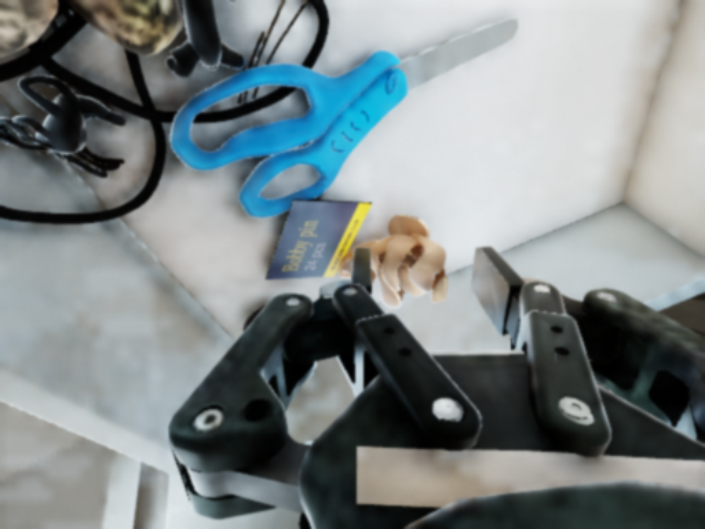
Please report the distance between the lens and the tan clip at (386, 265).
A: 34.7 cm B: 17.4 cm C: 4.4 cm D: 8.7 cm
Answer: B
Give me the range from the camera to the hair tie at (106, 95).
A: 6.2 cm B: 3.2 cm C: 12.1 cm
Answer: C
How far is the surface at (245, 15) from me, looking through this camera?
A: 20.9 cm B: 12.4 cm C: 7.3 cm
Answer: B
Checking: how far is the surface at (490, 436) from my camera right now?
A: 13.7 cm B: 7.5 cm C: 4.1 cm D: 2.2 cm
Answer: B
the surface at (678, 0) or the surface at (628, 112) nearer to camera
A: the surface at (628, 112) B: the surface at (678, 0)
Answer: B
Give the depth of the surface at (583, 312) relative to the camera.
A: 7.4 cm B: 12.1 cm C: 19.7 cm
Answer: B
